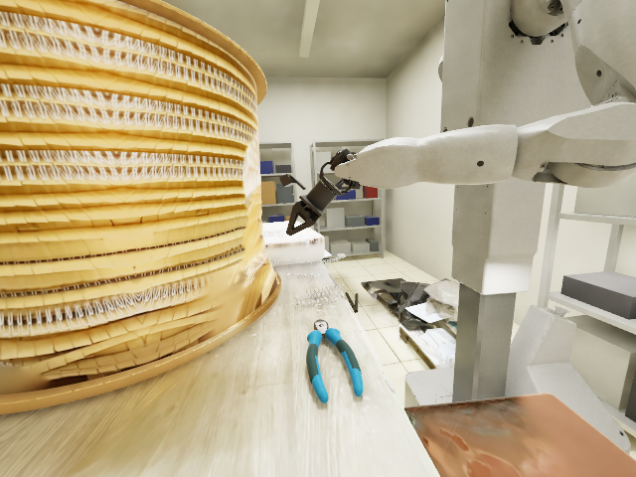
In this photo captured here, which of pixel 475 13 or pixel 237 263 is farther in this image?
pixel 475 13

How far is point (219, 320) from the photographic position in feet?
1.159

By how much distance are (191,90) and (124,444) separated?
37.1 cm

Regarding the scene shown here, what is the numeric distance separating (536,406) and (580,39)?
634 millimetres

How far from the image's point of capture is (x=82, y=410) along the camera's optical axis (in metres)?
0.251

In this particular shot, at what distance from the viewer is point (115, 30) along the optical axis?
0.248m

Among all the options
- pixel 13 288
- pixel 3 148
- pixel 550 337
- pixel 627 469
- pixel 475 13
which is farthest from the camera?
pixel 550 337

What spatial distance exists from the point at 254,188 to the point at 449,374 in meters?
1.239

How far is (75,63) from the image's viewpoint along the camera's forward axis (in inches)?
9.31

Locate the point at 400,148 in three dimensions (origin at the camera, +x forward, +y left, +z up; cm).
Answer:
(47.7, -16.1, 17.5)

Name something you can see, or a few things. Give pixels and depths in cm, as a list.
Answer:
- scrap papers (438, 338): 153.1 cm
- blue handled pliers (322, 331): 34.2 cm

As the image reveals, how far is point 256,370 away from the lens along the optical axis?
0.294 m

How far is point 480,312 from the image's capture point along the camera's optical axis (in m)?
0.785

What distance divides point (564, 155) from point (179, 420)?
606 mm

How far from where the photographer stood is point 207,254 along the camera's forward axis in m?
0.344

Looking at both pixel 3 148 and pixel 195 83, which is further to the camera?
pixel 195 83

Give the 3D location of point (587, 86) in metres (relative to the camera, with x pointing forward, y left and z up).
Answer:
(0.438, -0.484, 0.272)

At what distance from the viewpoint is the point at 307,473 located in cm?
18.4
